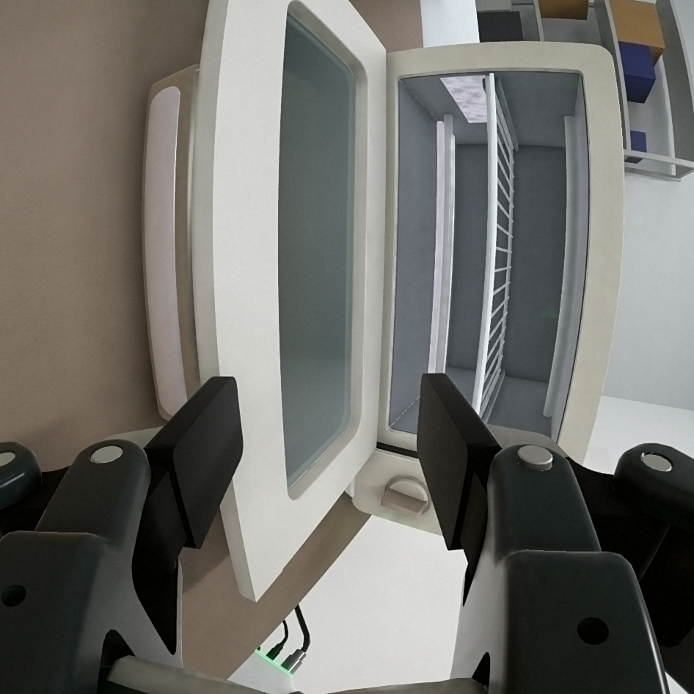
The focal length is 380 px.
Depth difference? the wire rack at (483,348) vs. the spot at pixel (150,278). Use inches. Answer in JSON.
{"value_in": 5}
Depth difference? the spot at pixel (571,197) vs. the spot at pixel (604,59). Use inches. Answer in JSON.
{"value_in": 4}
Depth difference? the spot at pixel (368,428) vs. the spot at pixel (155,381). Use inches. Answer in JSON.
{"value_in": 5}
Depth difference? the spot at pixel (285,598) vs. the spot at pixel (101,357). Use inches. Answer in JSON.
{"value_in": 5}
